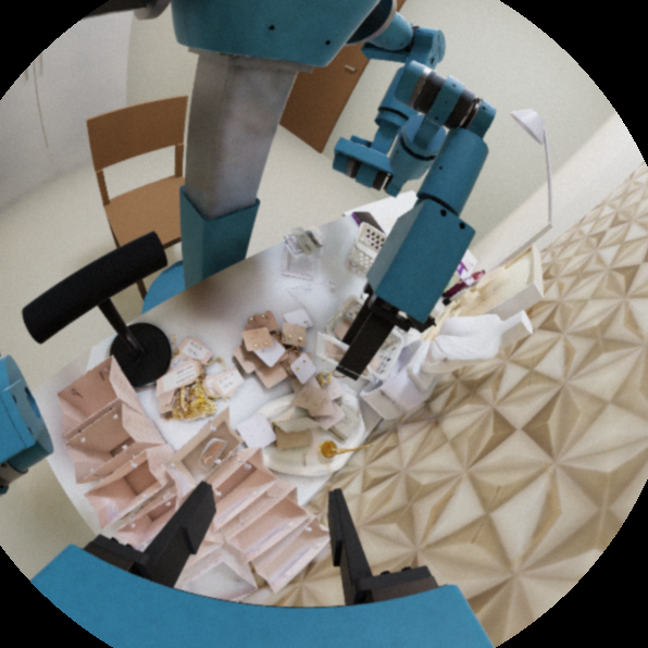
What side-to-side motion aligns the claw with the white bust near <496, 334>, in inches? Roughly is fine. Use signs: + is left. -11
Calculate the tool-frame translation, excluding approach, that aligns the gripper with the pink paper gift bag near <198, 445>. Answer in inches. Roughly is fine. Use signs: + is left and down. [6, 4]
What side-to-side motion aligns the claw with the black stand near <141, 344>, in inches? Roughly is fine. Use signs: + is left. 10
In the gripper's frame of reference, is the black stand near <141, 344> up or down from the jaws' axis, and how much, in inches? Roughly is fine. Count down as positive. -3
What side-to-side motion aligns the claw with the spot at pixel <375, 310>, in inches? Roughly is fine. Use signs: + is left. -3
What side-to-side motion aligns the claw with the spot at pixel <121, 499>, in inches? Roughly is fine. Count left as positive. 9
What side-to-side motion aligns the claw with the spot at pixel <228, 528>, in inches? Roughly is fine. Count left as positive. 3
